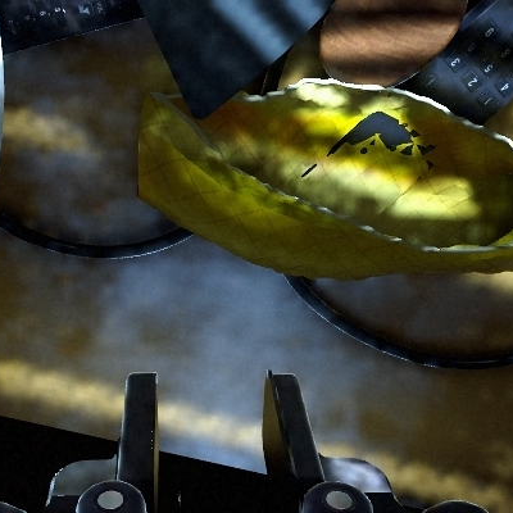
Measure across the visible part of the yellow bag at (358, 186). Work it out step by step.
Physical size ~ 9.8 cm
Endpoints: (354, 279), (363, 86)
Size in the image = sqrt((363 - 354)**2 + (279 - 86)**2) = 193 px
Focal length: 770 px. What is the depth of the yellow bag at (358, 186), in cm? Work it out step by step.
Distance from the camera = focal length * physical size / size in the image = 770 * 9.8 / 193 = 39.1 cm
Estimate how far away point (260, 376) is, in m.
0.47
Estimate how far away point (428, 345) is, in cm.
45.9
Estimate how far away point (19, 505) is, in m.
1.50
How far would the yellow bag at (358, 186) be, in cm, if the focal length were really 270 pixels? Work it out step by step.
Distance from the camera = focal length * physical size / size in the image = 270 * 9.8 / 193 = 13.7 cm
